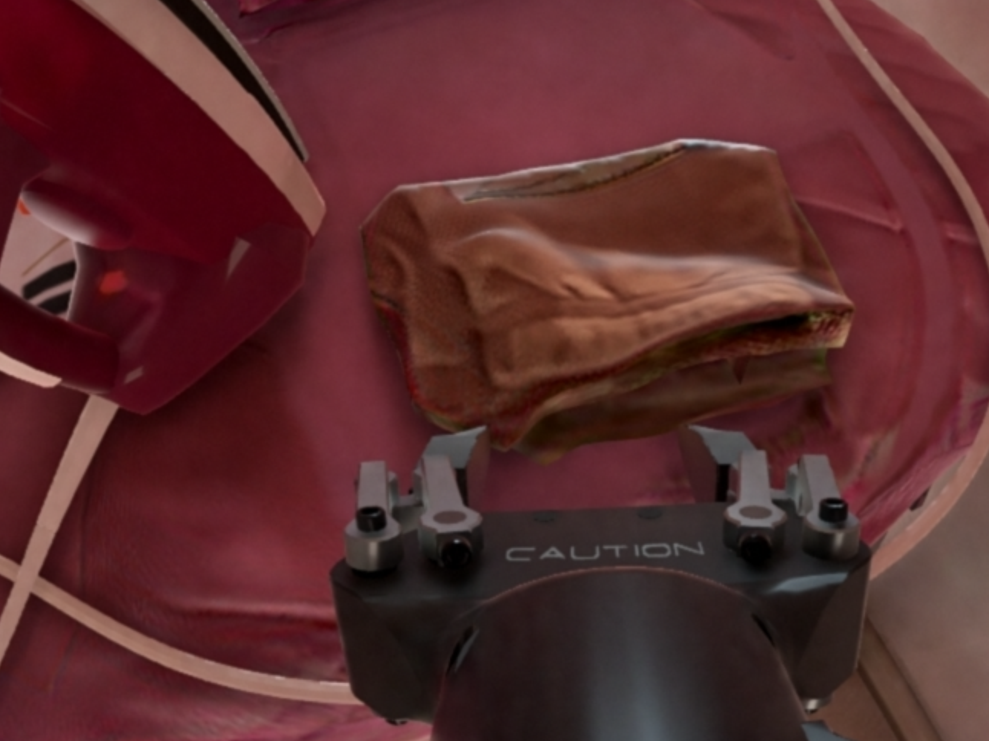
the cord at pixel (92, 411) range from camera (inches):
9
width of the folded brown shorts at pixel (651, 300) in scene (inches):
6
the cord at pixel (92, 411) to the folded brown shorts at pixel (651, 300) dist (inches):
8
